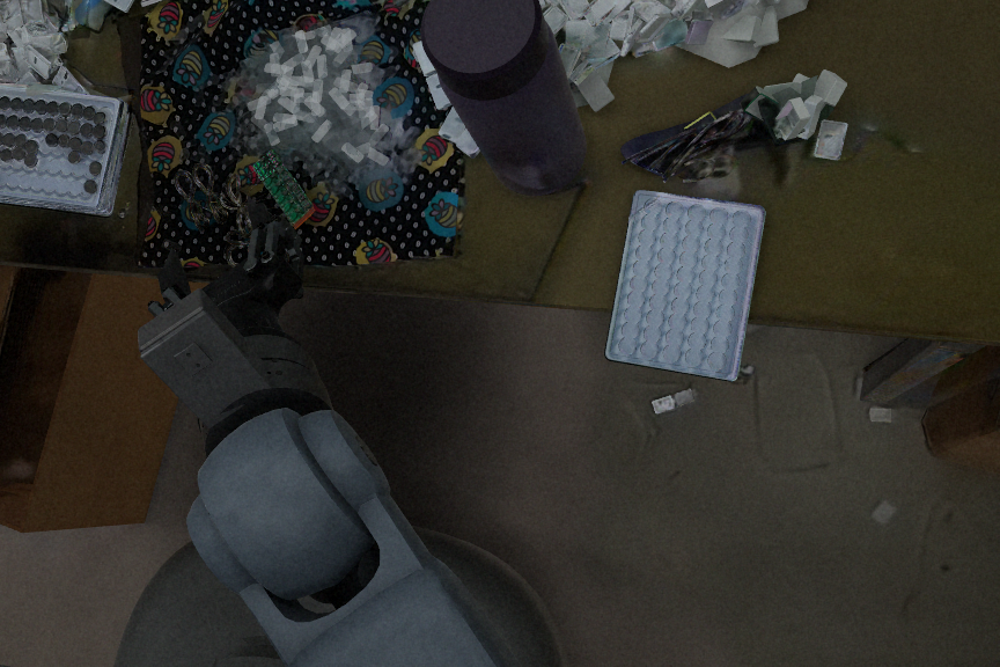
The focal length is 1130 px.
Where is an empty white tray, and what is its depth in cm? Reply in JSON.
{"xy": [685, 294], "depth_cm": 81.8}
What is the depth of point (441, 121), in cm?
88.5
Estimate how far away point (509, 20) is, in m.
0.621
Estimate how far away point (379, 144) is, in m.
0.892
